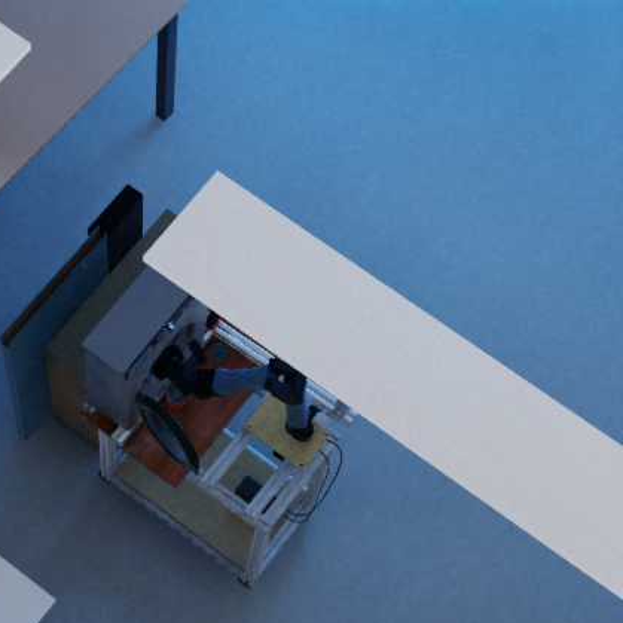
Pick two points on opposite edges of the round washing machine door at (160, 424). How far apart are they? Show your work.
Actual size ≈ 27.3 cm
Endpoints: (139, 396), (198, 474)
Size in pixels = sqrt((198 - 139)^2 + (474 - 396)^2) = 98 px
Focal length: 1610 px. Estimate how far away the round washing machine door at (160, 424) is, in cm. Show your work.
Distance from the camera = focal length * actual size / size in pixels = 1610 * 27.3 / 98 = 448.5 cm
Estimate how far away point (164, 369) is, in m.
4.486
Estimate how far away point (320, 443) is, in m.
4.698
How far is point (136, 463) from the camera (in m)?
5.363
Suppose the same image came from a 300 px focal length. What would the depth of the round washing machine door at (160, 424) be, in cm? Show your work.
Distance from the camera = focal length * actual size / size in pixels = 300 * 27.3 / 98 = 83.6 cm
